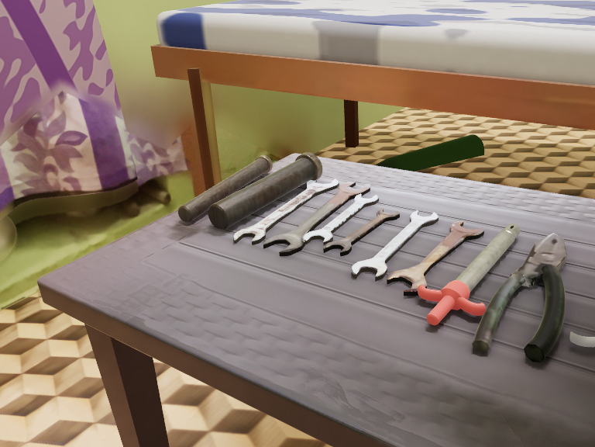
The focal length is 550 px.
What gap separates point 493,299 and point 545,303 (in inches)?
1.52

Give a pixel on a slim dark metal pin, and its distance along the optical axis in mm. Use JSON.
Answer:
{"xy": [221, 193], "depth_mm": 661}

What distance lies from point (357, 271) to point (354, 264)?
0.013 m

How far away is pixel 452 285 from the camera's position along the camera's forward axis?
43.6cm

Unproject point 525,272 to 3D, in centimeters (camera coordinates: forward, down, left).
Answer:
(46.1, 4.1, -19.1)

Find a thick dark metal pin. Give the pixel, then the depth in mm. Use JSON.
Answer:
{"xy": [251, 201], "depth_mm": 613}

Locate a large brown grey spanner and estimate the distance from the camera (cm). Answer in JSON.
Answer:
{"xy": [333, 205], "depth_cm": 62.9}

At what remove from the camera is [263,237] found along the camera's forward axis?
0.570m

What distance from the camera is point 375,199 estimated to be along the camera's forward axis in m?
0.637

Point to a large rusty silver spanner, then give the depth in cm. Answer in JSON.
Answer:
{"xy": [289, 209], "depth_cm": 62.8}

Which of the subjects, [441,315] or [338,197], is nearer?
[441,315]

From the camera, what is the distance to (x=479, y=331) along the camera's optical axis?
0.395 meters

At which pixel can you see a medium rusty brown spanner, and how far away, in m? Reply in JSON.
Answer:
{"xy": [441, 251], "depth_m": 0.512}

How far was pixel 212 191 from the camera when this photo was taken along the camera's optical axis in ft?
2.146

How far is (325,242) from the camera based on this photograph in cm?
55.0

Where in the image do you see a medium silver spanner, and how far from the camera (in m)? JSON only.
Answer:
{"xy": [402, 240], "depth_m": 0.539}

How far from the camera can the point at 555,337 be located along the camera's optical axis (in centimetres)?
38.2

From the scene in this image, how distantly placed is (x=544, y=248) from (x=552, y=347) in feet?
0.466

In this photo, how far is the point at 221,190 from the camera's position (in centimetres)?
66.4

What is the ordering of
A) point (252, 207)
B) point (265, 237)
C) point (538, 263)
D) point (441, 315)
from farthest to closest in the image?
point (252, 207) > point (265, 237) > point (538, 263) > point (441, 315)

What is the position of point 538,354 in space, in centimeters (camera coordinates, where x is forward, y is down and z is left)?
(37.1, 8.8, -16.2)

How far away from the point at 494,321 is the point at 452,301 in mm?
36

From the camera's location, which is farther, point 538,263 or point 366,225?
point 366,225
